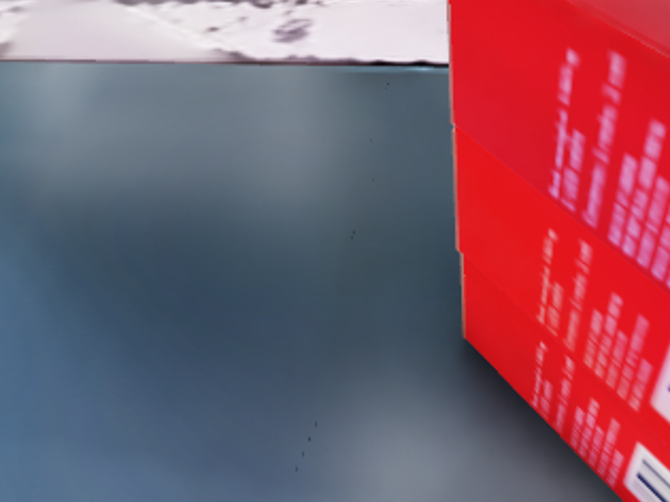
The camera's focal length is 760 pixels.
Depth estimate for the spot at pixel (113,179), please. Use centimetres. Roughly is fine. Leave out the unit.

29

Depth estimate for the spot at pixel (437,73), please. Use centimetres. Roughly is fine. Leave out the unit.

30

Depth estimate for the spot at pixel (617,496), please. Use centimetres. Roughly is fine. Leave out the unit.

19

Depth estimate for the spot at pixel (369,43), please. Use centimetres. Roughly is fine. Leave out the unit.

32

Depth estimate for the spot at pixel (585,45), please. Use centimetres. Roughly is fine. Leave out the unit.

11

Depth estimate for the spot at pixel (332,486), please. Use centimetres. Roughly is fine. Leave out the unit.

21

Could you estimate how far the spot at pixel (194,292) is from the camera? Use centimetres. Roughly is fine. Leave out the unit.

25

